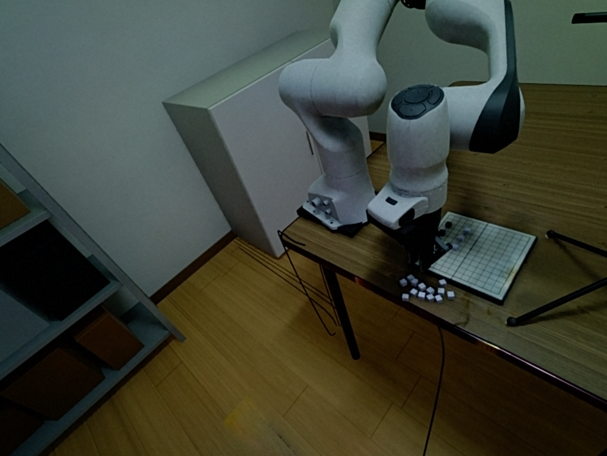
In this picture, how far from the camera is point (101, 253)?
(1) 4.23 m (2) 1.24 m (3) 2.29 m (4) 0.67 m
(2) 1.24 m
In this picture, how far from the camera is point (204, 5)?
(1) 0.82 m (2) 1.59 m
(2) 1.59 m
In this picture, how far from the camera is point (111, 361)?
(1) 2.64 m (2) 1.45 m
(2) 1.45 m
In this picture, how far from the camera is point (364, 231)?
(1) 0.48 m (2) 0.83 m
(2) 0.83 m
In this picture, how far from the camera is point (299, 8)?
(1) 0.98 m (2) 1.99 m
(2) 1.99 m
In this picture, how far from the camera is point (300, 309)?
(1) 2.76 m (2) 8.05 m (3) 4.71 m (4) 1.62 m
(4) 1.62 m
Work out how far point (280, 18) is from the camera's viewpoint.
(1) 1.92 m (2) 1.14 m
(1) 1.92 m
